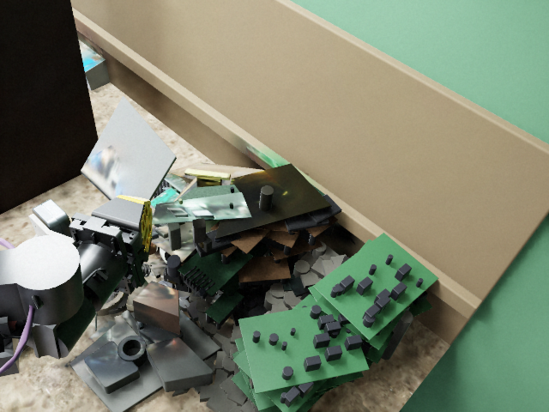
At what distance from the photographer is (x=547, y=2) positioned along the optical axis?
1.794 feet

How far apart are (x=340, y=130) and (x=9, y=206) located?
0.62 metres

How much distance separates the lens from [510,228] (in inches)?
27.52

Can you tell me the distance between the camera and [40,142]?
0.96 m

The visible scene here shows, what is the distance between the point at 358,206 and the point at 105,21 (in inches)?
26.73

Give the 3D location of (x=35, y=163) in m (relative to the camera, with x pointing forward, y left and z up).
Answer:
(0.981, 0.433, 0.077)

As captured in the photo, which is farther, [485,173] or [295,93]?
[295,93]

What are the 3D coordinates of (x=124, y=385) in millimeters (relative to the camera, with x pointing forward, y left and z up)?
(803, 222, -266)

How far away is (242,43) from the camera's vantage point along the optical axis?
87.5cm

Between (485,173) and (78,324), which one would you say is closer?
(78,324)

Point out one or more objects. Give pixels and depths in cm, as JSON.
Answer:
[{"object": "dark grey block", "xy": [123, 371], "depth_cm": 79.1}, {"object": "flat grey panel", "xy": [118, 147], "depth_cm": 72.4}, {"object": "green board", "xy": [210, 208], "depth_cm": 84.4}, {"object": "dark board", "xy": [297, 196], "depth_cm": 85.7}, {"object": "brown block", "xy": [149, 304], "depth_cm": 78.7}]

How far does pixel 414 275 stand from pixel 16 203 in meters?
0.72

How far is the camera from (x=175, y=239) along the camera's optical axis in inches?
32.90

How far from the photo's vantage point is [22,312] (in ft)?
1.55

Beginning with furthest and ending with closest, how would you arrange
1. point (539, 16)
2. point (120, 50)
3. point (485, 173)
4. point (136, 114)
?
point (120, 50)
point (136, 114)
point (485, 173)
point (539, 16)

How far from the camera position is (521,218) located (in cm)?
67.9

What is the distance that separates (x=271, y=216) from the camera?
0.83 m

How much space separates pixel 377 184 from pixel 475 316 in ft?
0.87
